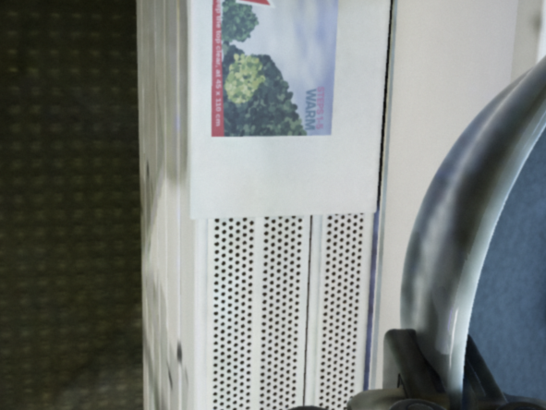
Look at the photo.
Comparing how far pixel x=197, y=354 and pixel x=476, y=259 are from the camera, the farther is pixel x=197, y=354.
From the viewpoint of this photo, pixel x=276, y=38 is 403 mm away.
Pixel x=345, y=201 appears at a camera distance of 439 mm.
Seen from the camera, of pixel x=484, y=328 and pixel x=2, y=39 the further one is pixel x=2, y=39.
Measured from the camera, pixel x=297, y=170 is 426 mm away.
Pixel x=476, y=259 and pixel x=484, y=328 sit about 71 mm from each other.
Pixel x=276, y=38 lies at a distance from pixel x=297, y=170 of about 81 mm.
